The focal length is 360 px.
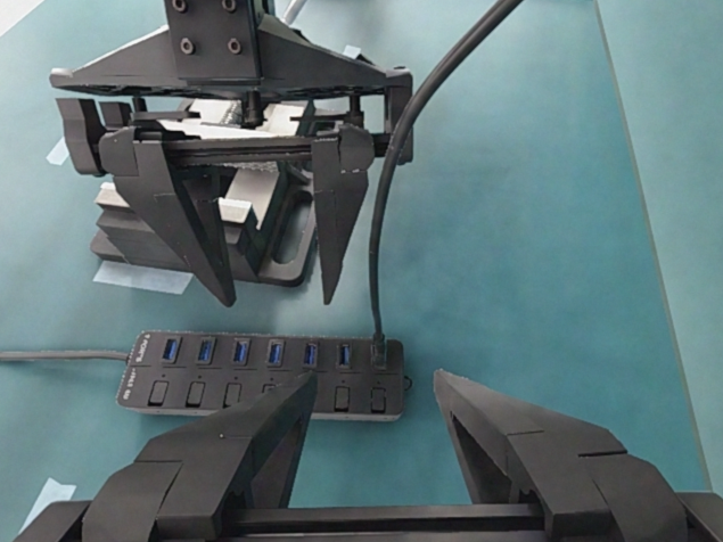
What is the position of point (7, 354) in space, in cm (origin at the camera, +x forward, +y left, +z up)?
(23.9, 22.9, -5.5)

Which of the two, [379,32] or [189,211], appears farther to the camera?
[379,32]

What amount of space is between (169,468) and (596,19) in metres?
0.628

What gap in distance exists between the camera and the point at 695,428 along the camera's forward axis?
0.691ft

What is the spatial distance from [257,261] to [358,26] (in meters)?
0.356

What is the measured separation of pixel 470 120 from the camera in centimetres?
36.7

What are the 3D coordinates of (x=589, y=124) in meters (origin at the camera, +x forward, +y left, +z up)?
(0.362, -0.229, 0.145)

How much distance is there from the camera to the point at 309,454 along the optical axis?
21.0 cm

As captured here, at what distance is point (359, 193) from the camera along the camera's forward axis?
0.163 meters

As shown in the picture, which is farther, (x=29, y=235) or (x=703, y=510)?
(x=29, y=235)

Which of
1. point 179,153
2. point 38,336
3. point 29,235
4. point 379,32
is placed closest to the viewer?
point 179,153

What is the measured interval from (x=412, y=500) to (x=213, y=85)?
22.4 centimetres

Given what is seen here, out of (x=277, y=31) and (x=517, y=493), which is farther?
(x=277, y=31)

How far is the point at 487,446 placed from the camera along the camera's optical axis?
3.74 inches

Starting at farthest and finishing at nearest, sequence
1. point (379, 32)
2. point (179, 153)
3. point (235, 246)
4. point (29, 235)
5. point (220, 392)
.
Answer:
point (379, 32)
point (29, 235)
point (235, 246)
point (220, 392)
point (179, 153)

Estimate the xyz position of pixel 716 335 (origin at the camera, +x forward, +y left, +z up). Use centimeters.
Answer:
(21.8, -22.6, -4.1)

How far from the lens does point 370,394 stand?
20.4 centimetres

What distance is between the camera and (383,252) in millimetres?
285

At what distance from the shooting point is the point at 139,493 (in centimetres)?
7.3

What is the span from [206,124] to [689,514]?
0.329 meters

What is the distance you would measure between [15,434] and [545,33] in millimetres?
625

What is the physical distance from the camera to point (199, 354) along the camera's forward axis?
0.707 ft

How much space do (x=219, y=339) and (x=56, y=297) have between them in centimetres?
14.4
